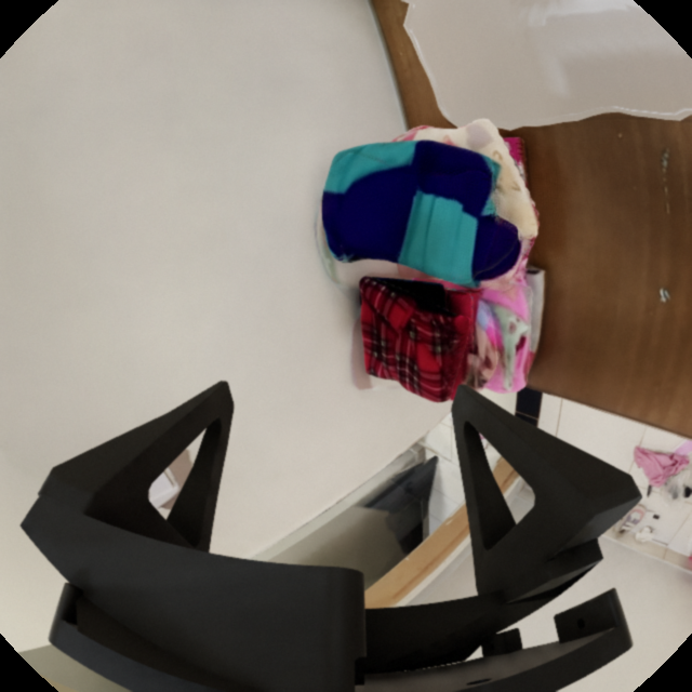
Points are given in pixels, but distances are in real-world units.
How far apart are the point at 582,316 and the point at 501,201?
8.23 inches

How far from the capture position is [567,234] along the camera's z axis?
297mm

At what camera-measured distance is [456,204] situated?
23.9 cm

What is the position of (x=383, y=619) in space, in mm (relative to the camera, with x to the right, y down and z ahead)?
(10, 74, 61)

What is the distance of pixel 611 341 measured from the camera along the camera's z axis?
0.966ft

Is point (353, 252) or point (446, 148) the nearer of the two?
point (446, 148)

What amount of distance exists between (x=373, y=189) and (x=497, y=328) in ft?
0.723

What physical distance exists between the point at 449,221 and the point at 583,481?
0.832 ft

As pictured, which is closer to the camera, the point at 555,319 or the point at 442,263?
the point at 442,263

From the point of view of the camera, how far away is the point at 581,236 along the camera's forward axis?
0.283 meters

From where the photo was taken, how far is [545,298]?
1.173 ft

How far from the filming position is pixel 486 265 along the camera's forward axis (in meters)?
0.255

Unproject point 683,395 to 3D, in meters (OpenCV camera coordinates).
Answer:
(0.423, 0.062, 0.216)

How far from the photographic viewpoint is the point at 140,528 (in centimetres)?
5.3

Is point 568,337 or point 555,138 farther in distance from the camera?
point 568,337

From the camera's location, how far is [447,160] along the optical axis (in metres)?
0.224

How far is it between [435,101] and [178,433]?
1.649 ft
